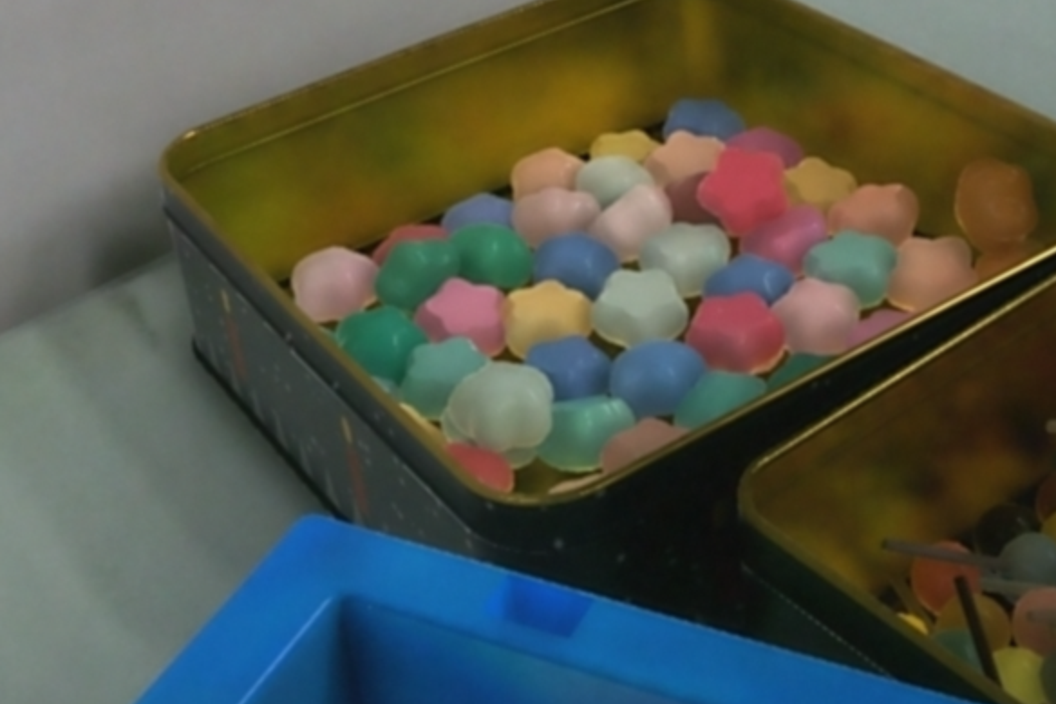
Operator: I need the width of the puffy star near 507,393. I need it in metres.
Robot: Around 0.023 meters, I'd say.
